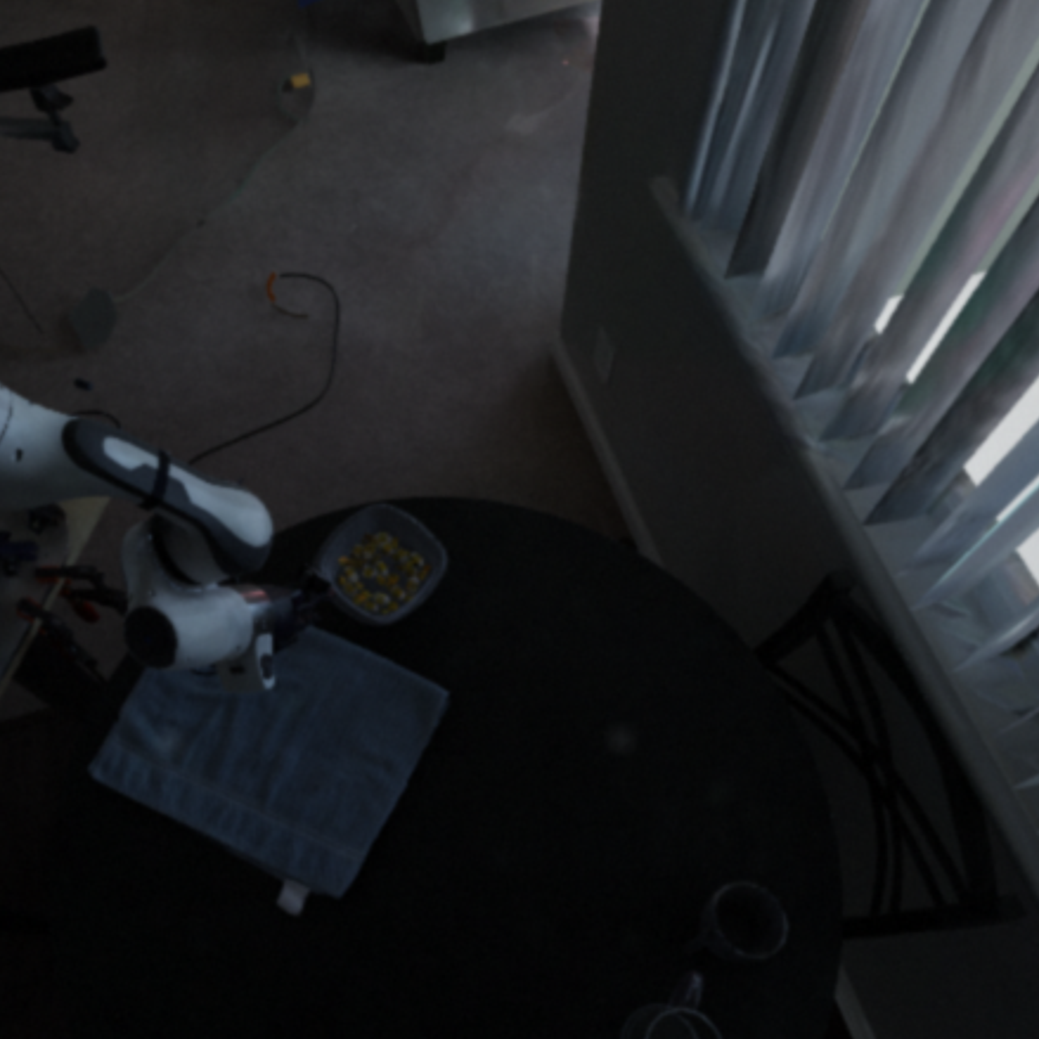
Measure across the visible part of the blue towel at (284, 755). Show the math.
Physical size ≈ 42.2 cm
Edges: (142, 675), (390, 814)
Apparent size = √((390 - 142)² + (814 - 675)²) = 284 px
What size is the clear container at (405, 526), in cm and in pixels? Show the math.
Physical size ≈ 17.8 cm
Edges: (338, 606), (422, 523)
Apparent size = √((422 - 338)² + (606 - 523)²) = 118 px
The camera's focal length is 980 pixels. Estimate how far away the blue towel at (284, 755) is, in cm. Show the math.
Depth = focal length × physical size / apparent size = 980 × 42.2 / 284 = 145.6 cm
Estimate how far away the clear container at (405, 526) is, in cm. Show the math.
Depth = focal length × physical size / apparent size = 980 × 17.8 / 118 = 147.8 cm
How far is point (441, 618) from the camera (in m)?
1.472
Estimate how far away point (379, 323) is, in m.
2.636
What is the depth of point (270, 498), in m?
2.439
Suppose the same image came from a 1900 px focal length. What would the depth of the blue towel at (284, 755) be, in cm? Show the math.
Depth = focal length × physical size / apparent size = 1900 × 42.2 / 284 = 282.3 cm
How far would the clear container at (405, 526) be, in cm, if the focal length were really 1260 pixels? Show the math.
Depth = focal length × physical size / apparent size = 1260 × 17.8 / 118 = 190.1 cm
